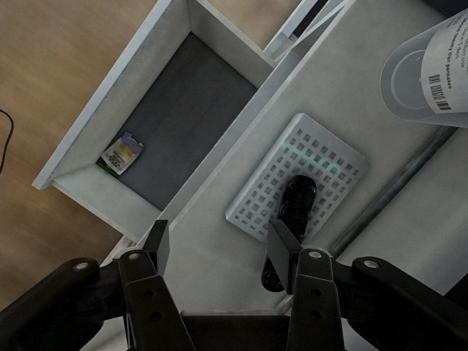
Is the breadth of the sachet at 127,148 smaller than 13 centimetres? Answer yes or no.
Yes.
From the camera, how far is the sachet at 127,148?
0.704 metres.
